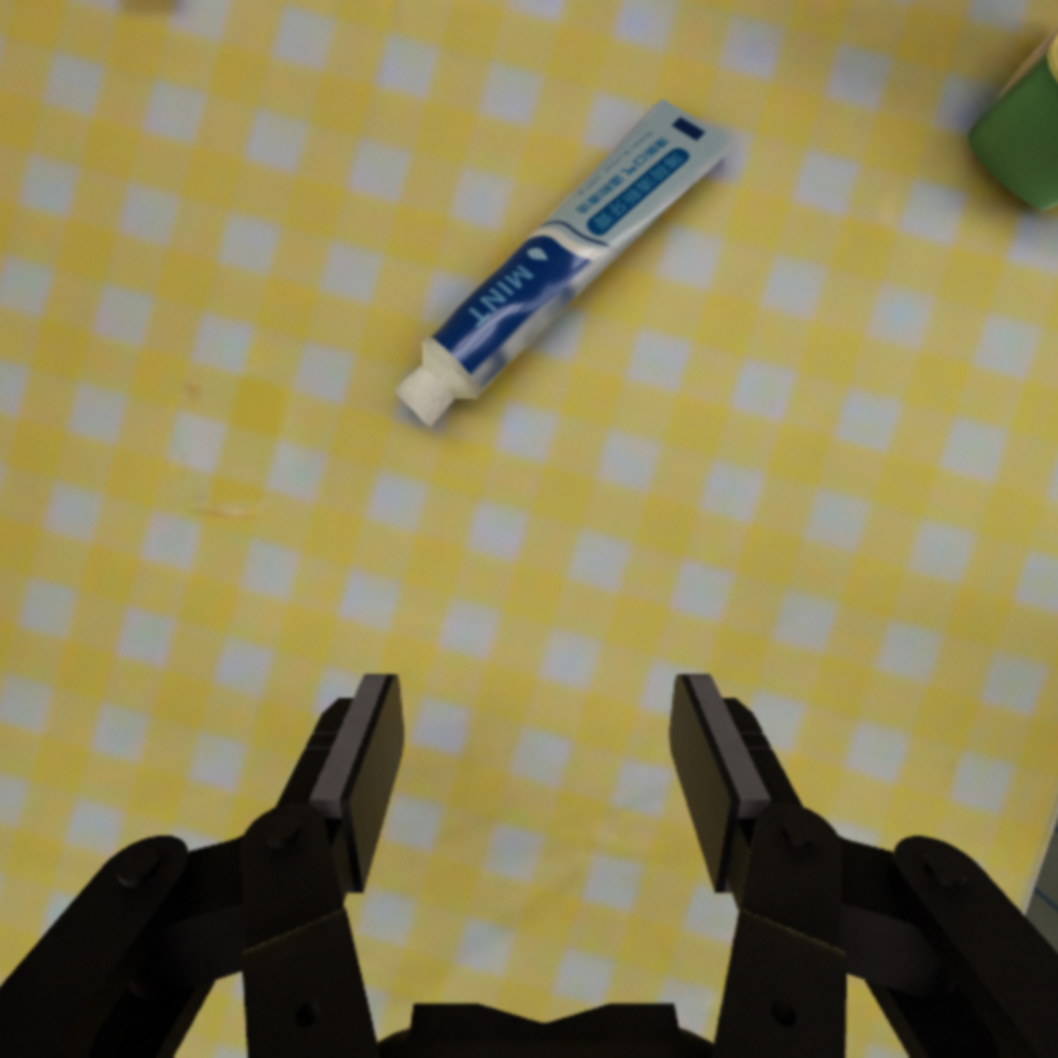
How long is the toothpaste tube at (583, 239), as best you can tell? 18.2 centimeters
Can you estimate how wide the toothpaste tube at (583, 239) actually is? 3.7 centimeters
